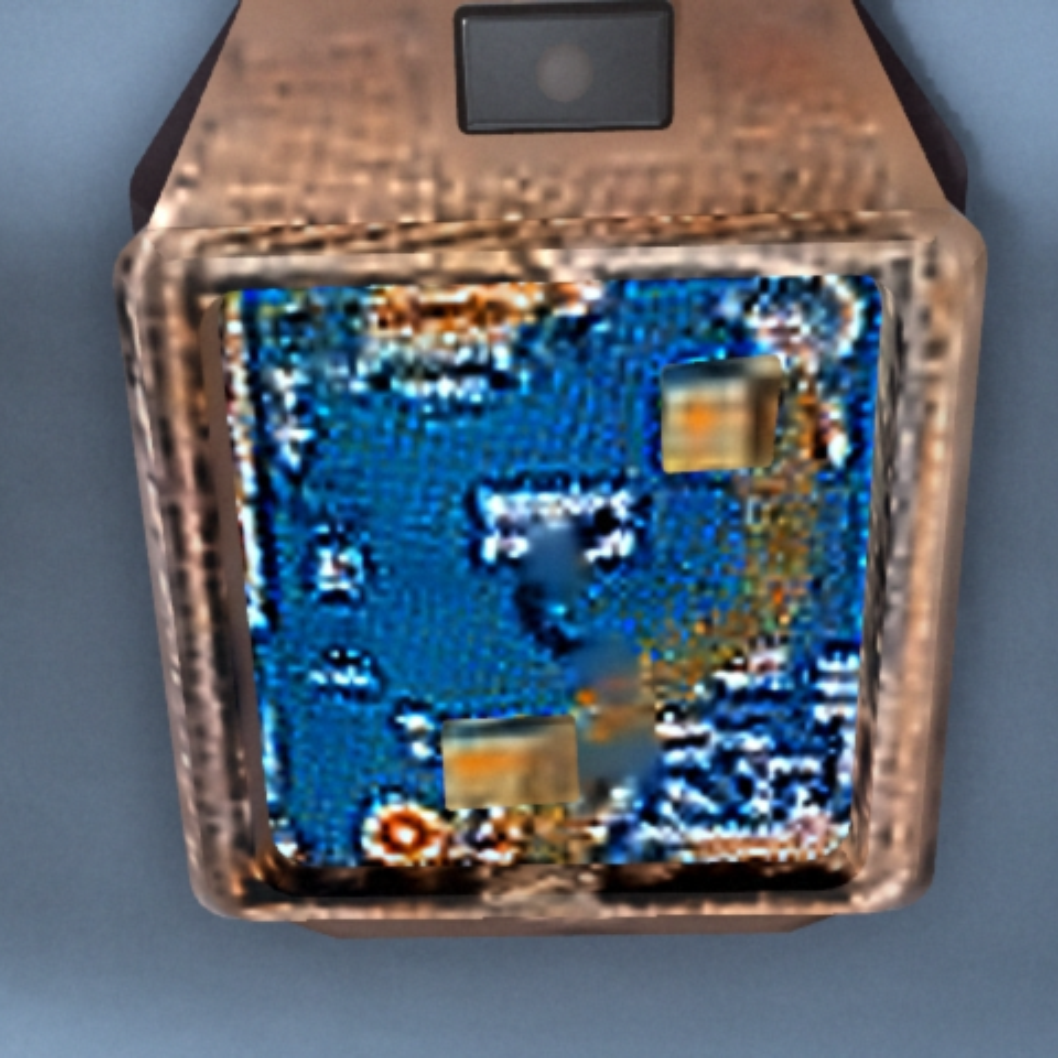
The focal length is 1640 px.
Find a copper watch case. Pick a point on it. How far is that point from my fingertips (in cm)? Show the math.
Where the fingertips would meet: at (495, 607), depth: about 7.7 cm
Copper watch case: at (649, 256), depth: about 7.5 cm
Ahead = object depth - fingertip depth = 7.5 - 7.7 = -0.2 cm
Right of the fingertips: about 0.7 cm
Down from the fingertips: about -1.6 cm
Total distance = sqrt(ahead^2 + right^2 + down^2) = sqrt((-0.2)^2 + 0.7^2 + (-1.6)^2) = 1.8 cm
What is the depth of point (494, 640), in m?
0.086
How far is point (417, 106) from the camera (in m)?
0.076
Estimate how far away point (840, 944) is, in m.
0.103
